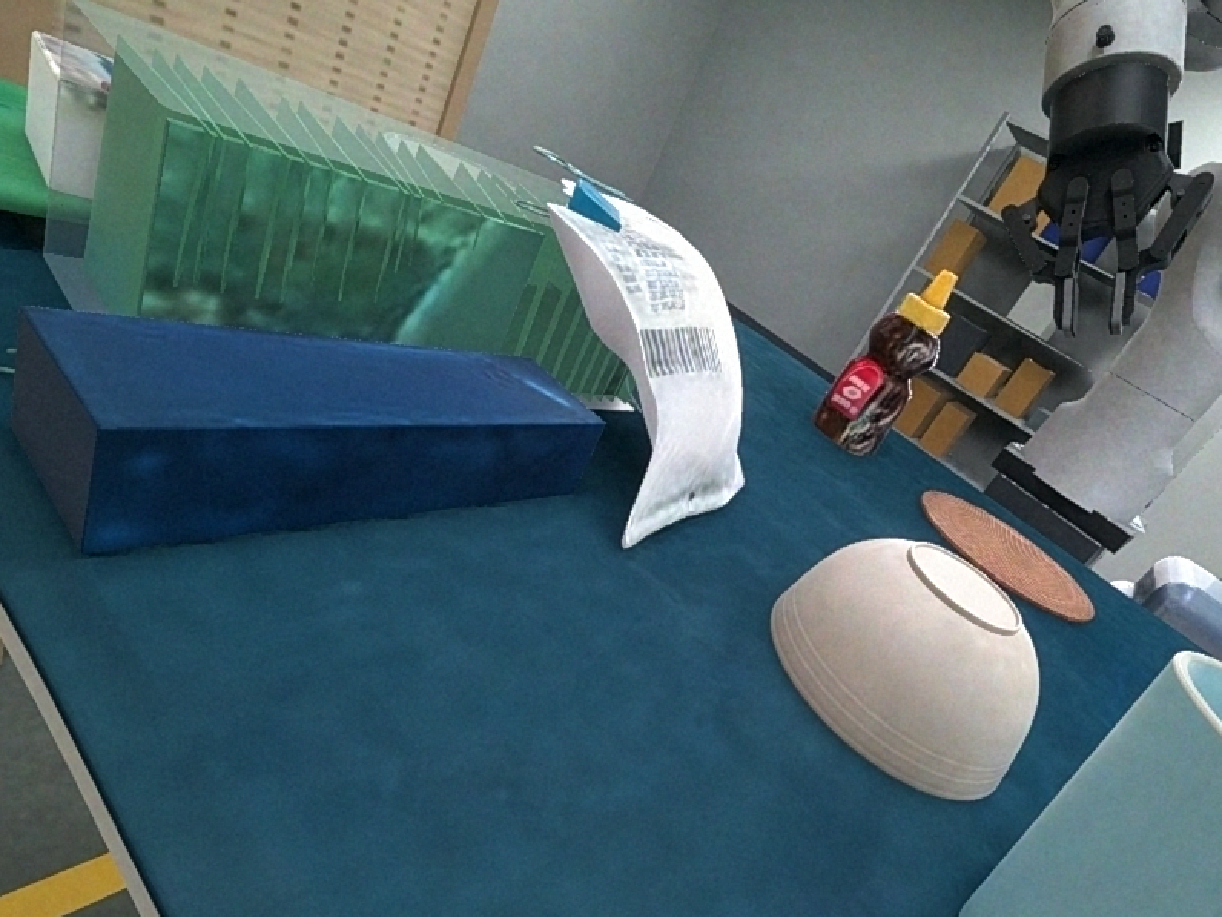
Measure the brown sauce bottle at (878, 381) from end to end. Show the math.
Actual size ≈ 11.3 cm
Endpoints: (837, 443), (916, 325)
Size in pixels = √((916 − 837)² + (443 − 325)²) = 142 px
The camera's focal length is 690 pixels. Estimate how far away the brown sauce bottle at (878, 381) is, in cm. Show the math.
Depth = focal length × actual size ÷ size in pixels = 690 × 11.3 ÷ 142 = 54.9 cm
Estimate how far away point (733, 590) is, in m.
0.30
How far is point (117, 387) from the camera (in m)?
0.17
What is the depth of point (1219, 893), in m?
0.14
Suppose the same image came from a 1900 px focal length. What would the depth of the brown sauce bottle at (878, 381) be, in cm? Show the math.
Depth = focal length × actual size ÷ size in pixels = 1900 × 11.3 ÷ 142 = 151.2 cm
